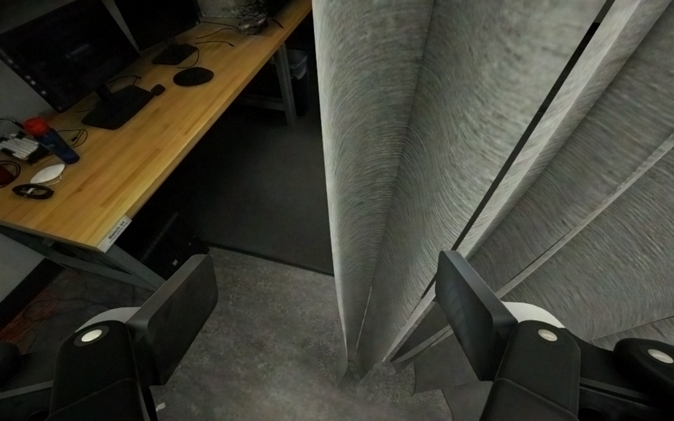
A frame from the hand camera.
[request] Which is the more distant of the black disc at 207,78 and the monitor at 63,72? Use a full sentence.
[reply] In this photo, of the black disc at 207,78 and the monitor at 63,72, the more distant one is the black disc.
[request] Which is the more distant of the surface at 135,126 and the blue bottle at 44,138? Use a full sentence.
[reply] In this photo, of the surface at 135,126 and the blue bottle at 44,138, the more distant one is the surface at 135,126.
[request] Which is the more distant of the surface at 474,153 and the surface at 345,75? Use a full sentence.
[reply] In this photo, of the surface at 474,153 and the surface at 345,75, the more distant one is the surface at 345,75.
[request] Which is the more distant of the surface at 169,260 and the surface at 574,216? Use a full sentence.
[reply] In this photo, of the surface at 169,260 and the surface at 574,216, the more distant one is the surface at 169,260.
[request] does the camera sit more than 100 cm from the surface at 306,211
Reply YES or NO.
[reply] YES.
